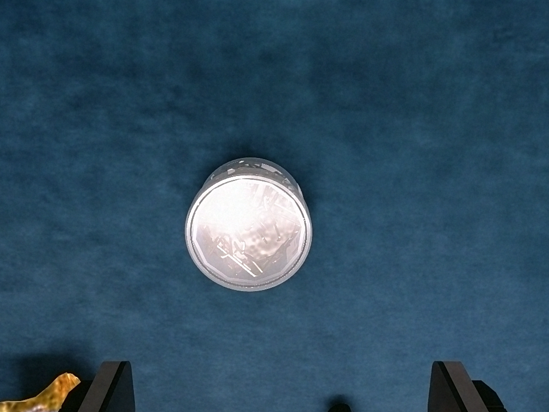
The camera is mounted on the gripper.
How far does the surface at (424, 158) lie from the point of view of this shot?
It's 27.1cm away.
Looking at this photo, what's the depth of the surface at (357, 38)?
It's about 25.2cm away.
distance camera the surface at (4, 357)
That's 30.5cm.
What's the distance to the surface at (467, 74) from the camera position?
Roughly 25.8cm.
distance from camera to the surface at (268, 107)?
It's roughly 26.2cm from the lens.
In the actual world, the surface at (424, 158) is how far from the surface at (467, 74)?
Looks like 4.4cm.
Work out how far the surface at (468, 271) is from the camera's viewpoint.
29.1cm or so.
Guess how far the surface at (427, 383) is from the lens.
Approximately 31.4cm.
